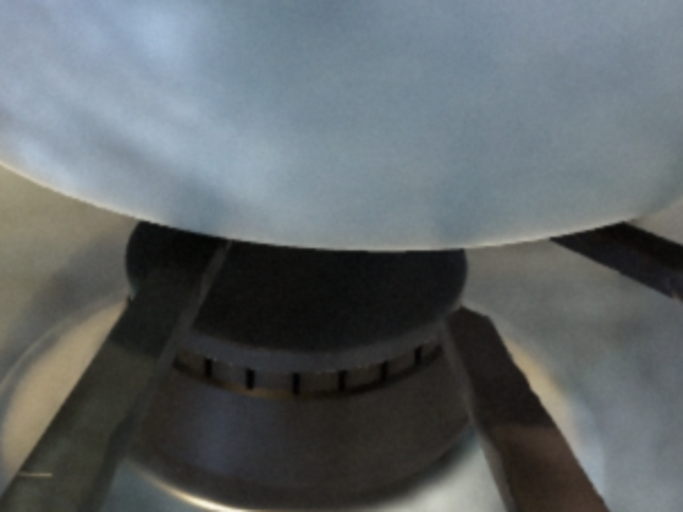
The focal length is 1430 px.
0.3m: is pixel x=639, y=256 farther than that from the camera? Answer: no
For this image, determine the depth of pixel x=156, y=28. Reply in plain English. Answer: The distance from the camera to pixel x=156, y=28 is 0.153m.
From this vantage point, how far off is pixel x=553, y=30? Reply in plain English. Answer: Relative to the camera, pixel x=553, y=30 sits at a depth of 0.151m.
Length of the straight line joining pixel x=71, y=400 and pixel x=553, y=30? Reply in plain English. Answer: The 3D distance between pixel x=71, y=400 and pixel x=553, y=30 comes to 0.070m.
